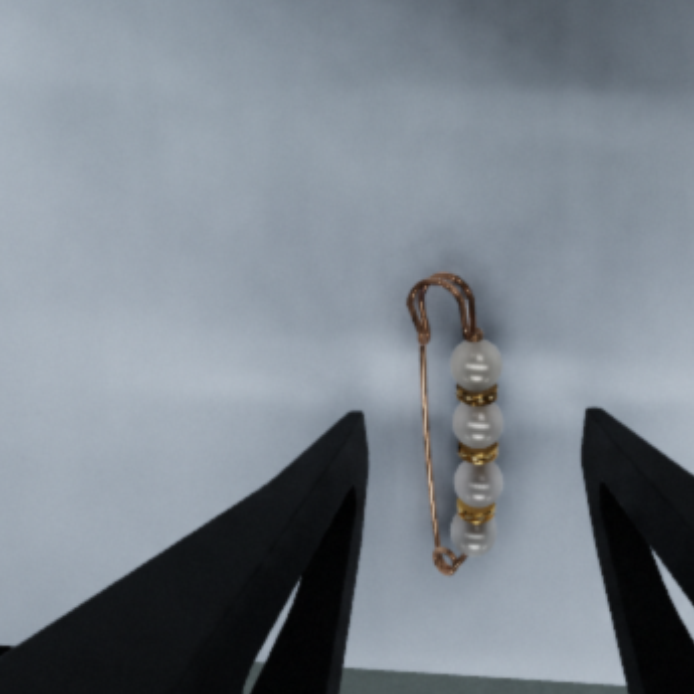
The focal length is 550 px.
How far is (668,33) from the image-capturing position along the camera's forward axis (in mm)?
86

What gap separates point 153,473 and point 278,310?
5.5 centimetres

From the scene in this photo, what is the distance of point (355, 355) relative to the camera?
124mm

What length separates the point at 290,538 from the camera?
7.3 centimetres

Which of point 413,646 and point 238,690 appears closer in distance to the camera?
point 238,690

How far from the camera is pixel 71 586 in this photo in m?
0.168

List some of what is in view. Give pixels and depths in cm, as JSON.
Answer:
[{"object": "pearl brooch", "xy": [479, 387], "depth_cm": 11.0}]

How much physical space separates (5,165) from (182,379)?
5.5 centimetres

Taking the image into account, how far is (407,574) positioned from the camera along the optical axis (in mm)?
148

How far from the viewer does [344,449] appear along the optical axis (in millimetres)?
97

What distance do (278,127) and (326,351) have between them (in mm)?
48

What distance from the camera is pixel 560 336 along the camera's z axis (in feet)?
0.372

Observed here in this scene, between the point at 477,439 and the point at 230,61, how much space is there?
89 mm

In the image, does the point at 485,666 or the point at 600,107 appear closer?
the point at 600,107

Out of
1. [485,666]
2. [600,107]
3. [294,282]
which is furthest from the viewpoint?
[485,666]

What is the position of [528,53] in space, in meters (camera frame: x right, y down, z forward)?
(0.033, -0.054, 0.092)

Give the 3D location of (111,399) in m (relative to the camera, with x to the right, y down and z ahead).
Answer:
(-0.052, 0.011, 0.140)

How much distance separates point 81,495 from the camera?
0.154 metres
